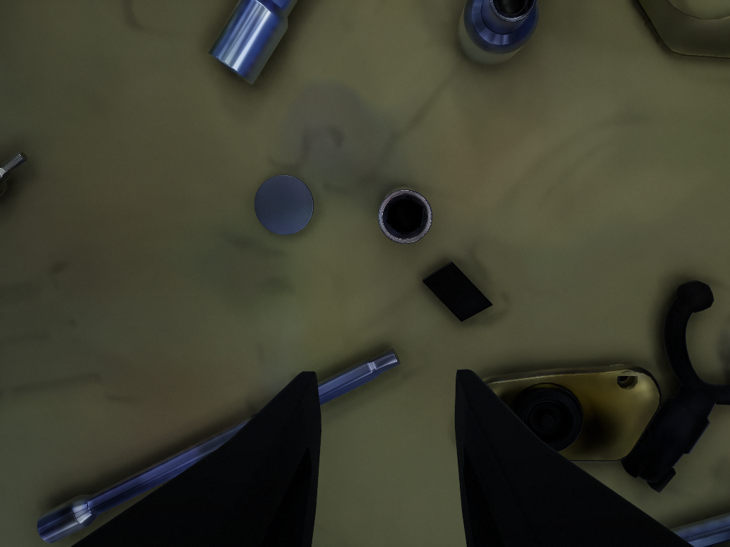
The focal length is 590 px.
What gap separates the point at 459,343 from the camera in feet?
0.691

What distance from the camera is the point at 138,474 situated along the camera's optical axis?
217 mm

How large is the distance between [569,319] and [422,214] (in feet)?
0.260

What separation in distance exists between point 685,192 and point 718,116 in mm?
26

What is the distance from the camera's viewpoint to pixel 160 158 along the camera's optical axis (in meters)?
0.206

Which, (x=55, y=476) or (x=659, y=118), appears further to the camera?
(x=55, y=476)

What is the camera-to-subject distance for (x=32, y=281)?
8.50 inches

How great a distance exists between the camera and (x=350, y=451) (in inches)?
8.65

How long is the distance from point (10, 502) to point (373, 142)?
0.652ft

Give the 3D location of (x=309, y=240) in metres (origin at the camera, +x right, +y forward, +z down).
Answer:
(-0.020, 0.208, -0.012)

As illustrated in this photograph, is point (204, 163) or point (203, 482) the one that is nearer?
point (203, 482)

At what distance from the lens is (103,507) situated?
21.9 centimetres

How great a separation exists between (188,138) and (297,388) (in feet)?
0.432

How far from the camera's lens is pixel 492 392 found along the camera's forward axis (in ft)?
0.321

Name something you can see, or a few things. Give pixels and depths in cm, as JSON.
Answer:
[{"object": "black curved bracket", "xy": [672, 419], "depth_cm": 19.9}]

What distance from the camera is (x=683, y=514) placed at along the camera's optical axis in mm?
217

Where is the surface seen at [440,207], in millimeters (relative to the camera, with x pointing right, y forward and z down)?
(26, 203, -23)

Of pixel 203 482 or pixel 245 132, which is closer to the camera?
pixel 203 482
